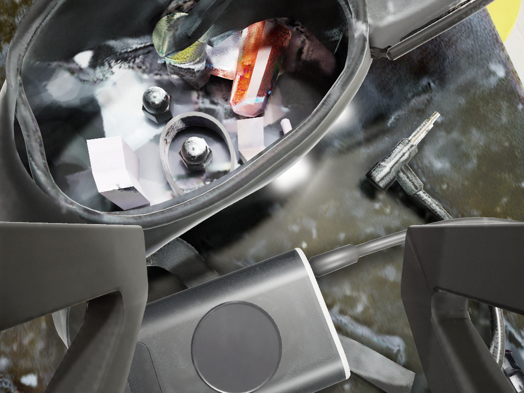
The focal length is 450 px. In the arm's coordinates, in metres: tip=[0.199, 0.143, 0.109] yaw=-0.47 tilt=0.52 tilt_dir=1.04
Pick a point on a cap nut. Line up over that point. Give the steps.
Cap nut: at (156, 99)
Going straight down, the gripper lands at: (256, 283)
Error right in the image ~ -0.061 m
Error up in the image ~ 0.111 m
Image right, in the arm's axes = (cos(yaw), sin(yaw)) = (cos(-0.47), sin(-0.47)) = (0.892, -0.453)
Image up, in the arm's axes = (-sin(yaw), cos(yaw)) = (0.453, 0.892)
Move = error right * image right + error up * image up = -0.061 * (0.892, -0.453) + 0.111 * (0.453, 0.892) = (-0.004, 0.127) m
Goal = tip + move = (0.199, 0.143) + (-0.004, 0.127) = (0.195, 0.270) m
Length of the move = sqrt((-0.004)**2 + 0.127**2) = 0.127 m
Already lined up (within 0.02 m)? 0.127 >= 0.02, so no
